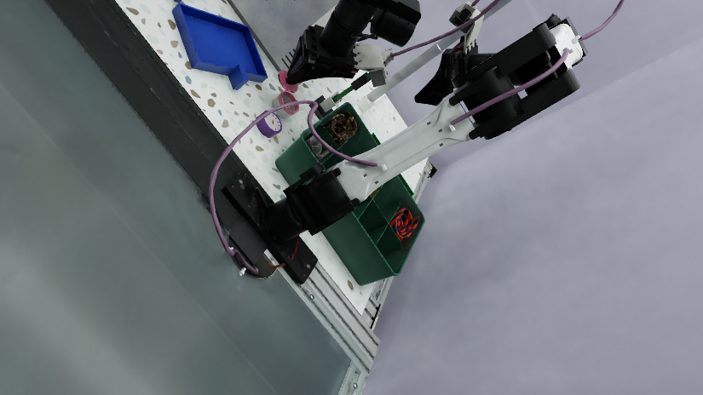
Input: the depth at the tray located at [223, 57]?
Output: 0.836 m
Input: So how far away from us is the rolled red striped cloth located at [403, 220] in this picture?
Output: 1.002 m
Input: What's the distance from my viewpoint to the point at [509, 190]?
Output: 1.041 m
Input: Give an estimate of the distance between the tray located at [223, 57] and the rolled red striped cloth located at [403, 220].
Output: 0.486 m
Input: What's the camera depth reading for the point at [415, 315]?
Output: 0.855 m
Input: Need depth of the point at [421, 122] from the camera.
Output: 0.631 m
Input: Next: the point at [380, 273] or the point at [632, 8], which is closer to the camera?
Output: The point at [380, 273]
